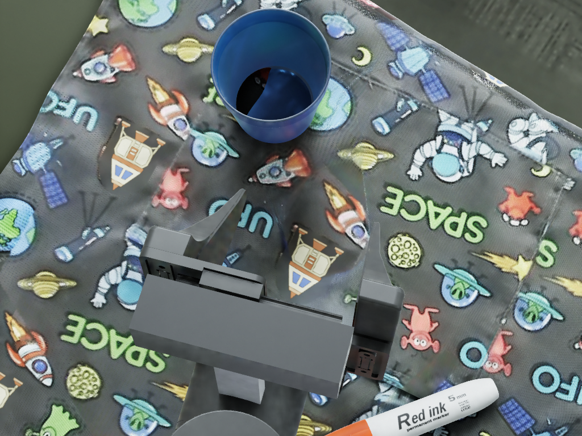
**How much more distant than the surface at (511, 96) is the surface at (578, 11)?**
81.2 cm.

**What depth would a depth sensor at the camera report for the blue cup at pixel (285, 50)?**
79.9 cm.

**How far away does the surface at (280, 187) sit from the point where this was shot?**
80.4 cm.

**What's the camera's distance to the surface at (431, 46)?**
83.0 cm.

**What is the direct line distance between the surface at (431, 46) and the blue cup at pixel (285, 50)?**
10.6 cm.

